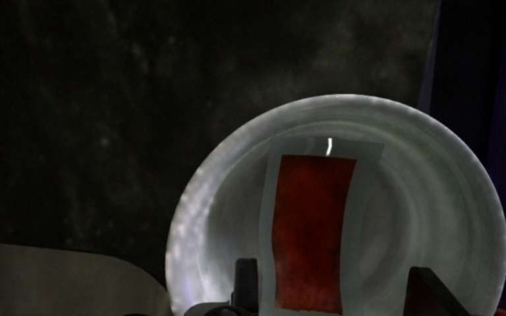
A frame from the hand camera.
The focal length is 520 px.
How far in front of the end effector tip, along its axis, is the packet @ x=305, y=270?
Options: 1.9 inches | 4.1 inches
1.9 inches
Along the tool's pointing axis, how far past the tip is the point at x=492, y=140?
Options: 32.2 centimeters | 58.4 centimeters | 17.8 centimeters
17.8 centimeters
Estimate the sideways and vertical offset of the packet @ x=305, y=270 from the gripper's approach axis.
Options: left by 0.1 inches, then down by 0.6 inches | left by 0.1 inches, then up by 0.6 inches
left by 0.1 inches, then down by 0.6 inches
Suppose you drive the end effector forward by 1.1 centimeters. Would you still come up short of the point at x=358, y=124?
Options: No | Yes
Yes
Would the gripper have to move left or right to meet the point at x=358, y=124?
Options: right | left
right
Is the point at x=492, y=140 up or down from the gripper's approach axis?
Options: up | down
up
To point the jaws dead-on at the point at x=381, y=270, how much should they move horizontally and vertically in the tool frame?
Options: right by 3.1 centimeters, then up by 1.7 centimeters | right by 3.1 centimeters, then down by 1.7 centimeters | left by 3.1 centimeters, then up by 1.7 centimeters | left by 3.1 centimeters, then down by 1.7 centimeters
right by 3.1 centimeters, then down by 1.7 centimeters
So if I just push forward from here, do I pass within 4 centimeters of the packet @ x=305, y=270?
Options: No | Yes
Yes
